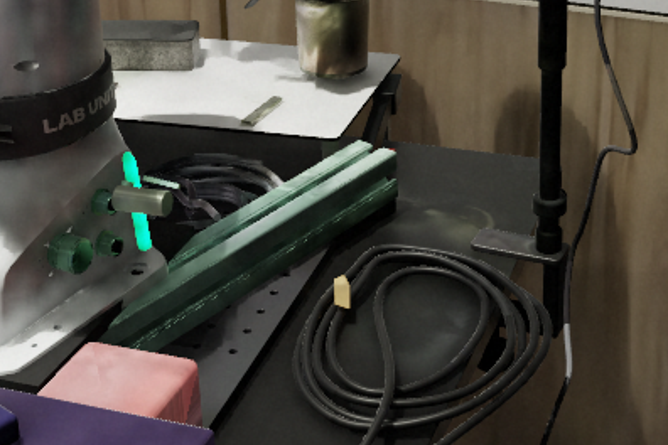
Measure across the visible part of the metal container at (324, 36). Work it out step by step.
True size ≈ 6.1 cm
Opposite edges: (296, 29), (369, 29)
Apparent size = 369 − 296 = 73 px
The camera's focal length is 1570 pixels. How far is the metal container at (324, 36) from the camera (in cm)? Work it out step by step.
Distance = focal length × true size ÷ apparent size = 1570 × 6.1 ÷ 73 = 131.2 cm
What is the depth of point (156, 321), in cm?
102.8
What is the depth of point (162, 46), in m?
1.328
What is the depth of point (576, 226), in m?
1.701
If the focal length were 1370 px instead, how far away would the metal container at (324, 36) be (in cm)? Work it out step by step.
Distance = focal length × true size ÷ apparent size = 1370 × 6.1 ÷ 73 = 114.5 cm
